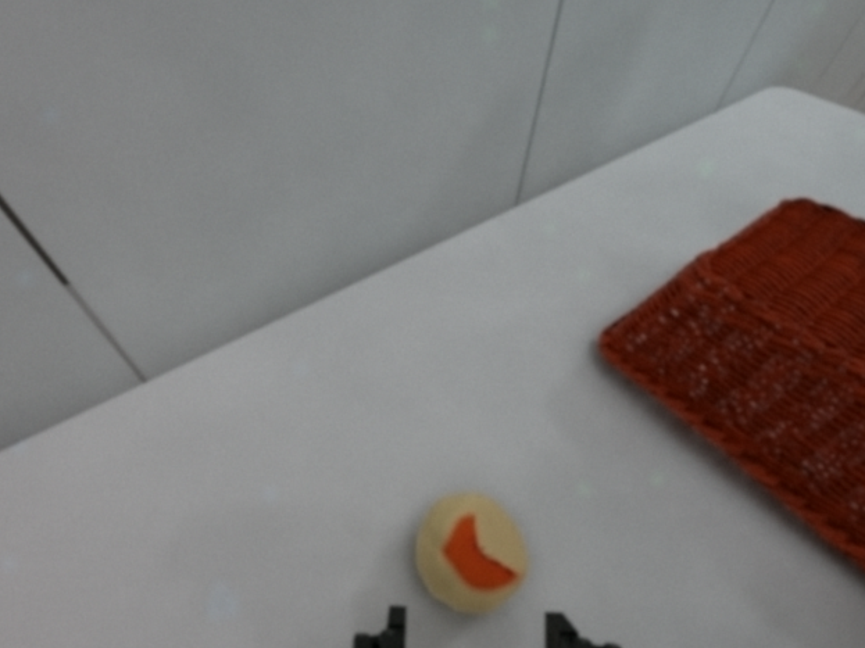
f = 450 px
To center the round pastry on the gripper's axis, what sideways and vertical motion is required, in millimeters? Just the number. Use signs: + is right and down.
(+5, -35)
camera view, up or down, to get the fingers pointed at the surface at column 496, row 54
up
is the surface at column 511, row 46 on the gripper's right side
Yes.
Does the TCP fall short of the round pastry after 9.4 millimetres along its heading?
Yes.
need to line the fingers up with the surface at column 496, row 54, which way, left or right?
right
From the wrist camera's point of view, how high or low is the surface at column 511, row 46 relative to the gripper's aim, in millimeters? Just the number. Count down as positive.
-374
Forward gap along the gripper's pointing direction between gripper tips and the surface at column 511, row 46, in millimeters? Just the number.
105
